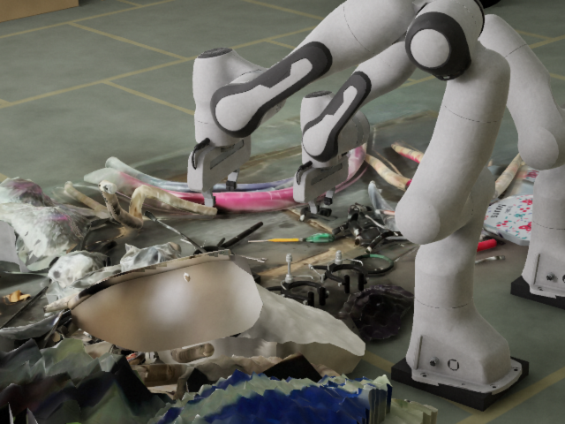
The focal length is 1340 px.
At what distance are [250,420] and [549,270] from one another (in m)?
1.165

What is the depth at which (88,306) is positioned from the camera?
231.2cm

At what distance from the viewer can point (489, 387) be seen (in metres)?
2.466

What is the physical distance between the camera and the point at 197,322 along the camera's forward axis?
224.8 cm

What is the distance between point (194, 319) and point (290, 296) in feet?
2.034

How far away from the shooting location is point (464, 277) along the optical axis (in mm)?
2465

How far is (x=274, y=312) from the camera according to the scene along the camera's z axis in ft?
8.479

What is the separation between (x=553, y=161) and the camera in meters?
2.690

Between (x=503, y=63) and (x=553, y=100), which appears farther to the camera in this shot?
(x=553, y=100)

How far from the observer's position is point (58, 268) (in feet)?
9.800

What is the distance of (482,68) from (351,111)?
0.756 metres

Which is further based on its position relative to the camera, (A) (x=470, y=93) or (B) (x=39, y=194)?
(B) (x=39, y=194)

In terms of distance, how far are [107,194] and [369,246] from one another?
618 mm

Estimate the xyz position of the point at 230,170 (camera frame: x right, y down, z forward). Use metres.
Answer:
(-0.101, -0.082, 2.606)

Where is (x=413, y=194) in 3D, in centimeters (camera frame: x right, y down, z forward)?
(23.2, -3.0, 236.3)

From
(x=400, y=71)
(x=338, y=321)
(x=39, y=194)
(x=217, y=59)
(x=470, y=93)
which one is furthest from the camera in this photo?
(x=39, y=194)

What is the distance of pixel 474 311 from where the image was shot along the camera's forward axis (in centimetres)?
251.7

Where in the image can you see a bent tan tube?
(116, 216)
